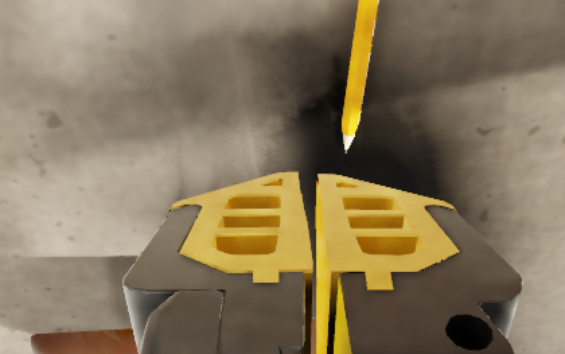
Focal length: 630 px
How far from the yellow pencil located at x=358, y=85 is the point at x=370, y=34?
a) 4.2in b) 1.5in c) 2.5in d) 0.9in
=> d) 0.9in
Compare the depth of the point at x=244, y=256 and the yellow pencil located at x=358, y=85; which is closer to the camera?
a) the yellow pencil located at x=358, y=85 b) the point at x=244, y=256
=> b) the point at x=244, y=256
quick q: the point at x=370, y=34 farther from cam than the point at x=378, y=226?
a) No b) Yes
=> b) Yes
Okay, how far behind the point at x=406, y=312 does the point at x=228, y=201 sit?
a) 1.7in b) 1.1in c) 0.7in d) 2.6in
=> a) 1.7in
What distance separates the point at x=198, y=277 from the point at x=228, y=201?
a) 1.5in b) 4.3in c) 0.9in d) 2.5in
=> a) 1.5in
